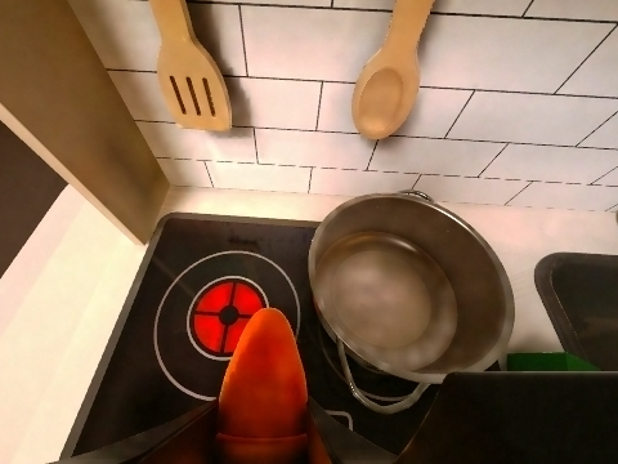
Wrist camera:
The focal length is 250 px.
more remote of the silver pot located at (416,293) and the wooden spoon located at (398,87):
silver pot
more remote of point (388,139) and the wooden slotted spatula located at (186,88):
point (388,139)
more remote of point (80,12) and point (169,242):
point (169,242)
